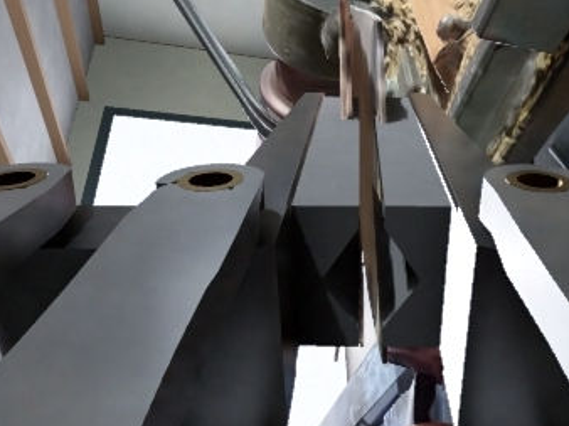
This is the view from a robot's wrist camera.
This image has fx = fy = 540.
Q1. Is the spot at [399, 307] more in the foreground than the spot at [467, 59]? (yes/no)
A1. Yes.

Q2. Is it the case that the spot at [266, 0] lies farther from the camera than the spot at [324, 329]? (yes/no)
A2. Yes.

Q3. Which has the lower depth value, the spot at [512, 150] or the spot at [345, 165]?
A3. The spot at [345, 165].

Q4. How far off is the spot at [551, 127] from whoever took this picture in cm?
A4. 25.2 centimeters.

Q5. Next, the distance between the spot at [399, 307] and the spot at [345, 165]. (in cm)
A5. 2.1 centimeters.

